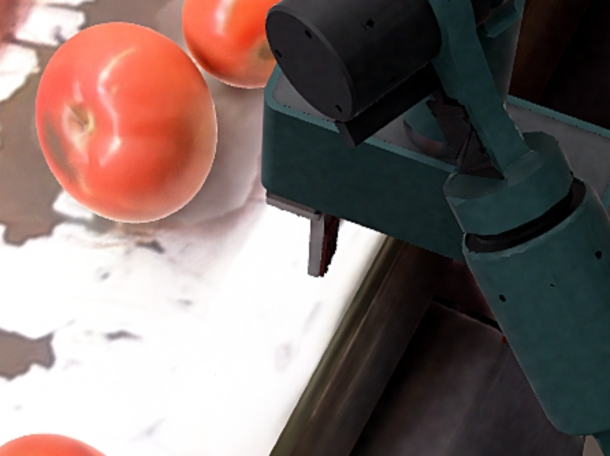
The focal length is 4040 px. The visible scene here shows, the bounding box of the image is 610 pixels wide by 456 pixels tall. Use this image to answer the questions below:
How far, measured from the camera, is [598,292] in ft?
5.282

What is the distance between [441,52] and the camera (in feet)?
5.177

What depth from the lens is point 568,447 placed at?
2.177m

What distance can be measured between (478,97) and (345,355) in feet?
1.222

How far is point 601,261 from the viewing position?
1611mm

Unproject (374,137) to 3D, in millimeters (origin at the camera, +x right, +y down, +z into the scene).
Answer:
(29, -38, 1711)

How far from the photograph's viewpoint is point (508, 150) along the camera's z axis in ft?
5.246

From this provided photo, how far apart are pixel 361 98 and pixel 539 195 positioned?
9.0 centimetres

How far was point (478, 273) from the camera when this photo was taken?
161.9 cm

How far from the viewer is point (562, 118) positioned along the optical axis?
172.1cm

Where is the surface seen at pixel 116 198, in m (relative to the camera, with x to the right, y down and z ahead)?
(-0.090, -0.014, 1.928)

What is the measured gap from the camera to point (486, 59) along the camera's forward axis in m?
1.633

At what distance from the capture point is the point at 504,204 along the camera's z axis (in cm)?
159.6

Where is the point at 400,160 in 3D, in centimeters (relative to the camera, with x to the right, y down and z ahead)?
(4.0, -2.9, 171.2)
